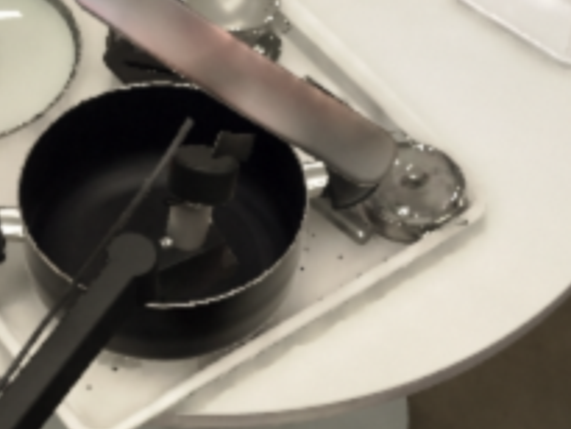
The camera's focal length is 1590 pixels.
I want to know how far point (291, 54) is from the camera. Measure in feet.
~5.2 feet

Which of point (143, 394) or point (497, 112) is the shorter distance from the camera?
point (143, 394)

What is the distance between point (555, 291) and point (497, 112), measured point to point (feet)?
~0.7 feet

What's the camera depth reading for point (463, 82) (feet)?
~5.2 feet

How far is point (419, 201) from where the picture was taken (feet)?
~4.7 feet

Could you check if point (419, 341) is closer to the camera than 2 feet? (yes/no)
no

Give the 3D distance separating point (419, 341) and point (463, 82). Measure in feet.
~1.1 feet

